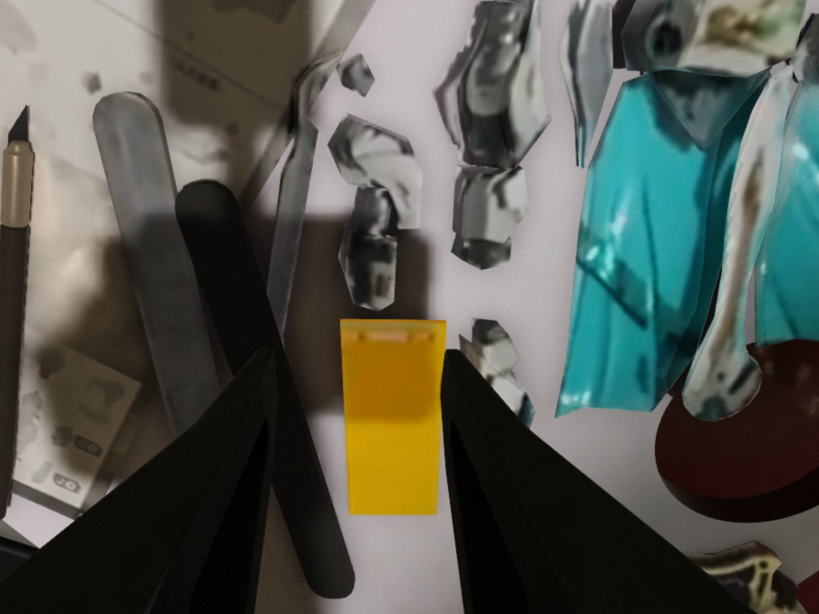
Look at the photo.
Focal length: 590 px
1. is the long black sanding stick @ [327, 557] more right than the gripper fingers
no
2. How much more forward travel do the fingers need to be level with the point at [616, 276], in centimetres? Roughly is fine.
7 centimetres more.
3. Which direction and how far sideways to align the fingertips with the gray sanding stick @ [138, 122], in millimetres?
About 67 millimetres to the left.
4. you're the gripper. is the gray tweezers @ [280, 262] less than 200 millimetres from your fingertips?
yes
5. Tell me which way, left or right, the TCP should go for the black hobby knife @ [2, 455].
Left, that's it.
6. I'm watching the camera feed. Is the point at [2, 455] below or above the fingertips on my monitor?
In the image, the point at [2, 455] is below the fingertips.
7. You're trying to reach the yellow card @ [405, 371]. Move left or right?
My answer: right.
